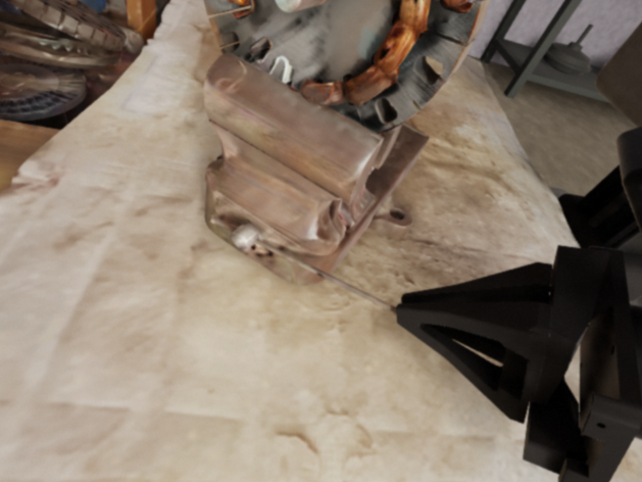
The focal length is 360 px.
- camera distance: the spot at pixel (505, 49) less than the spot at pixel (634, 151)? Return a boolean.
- False
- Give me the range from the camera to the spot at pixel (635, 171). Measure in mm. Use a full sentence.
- From the viewpoint of this photo, the spot at pixel (635, 171) is 108 millimetres away.
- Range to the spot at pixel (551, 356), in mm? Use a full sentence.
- The camera depth at the spot at pixel (551, 356) is 149 millimetres.
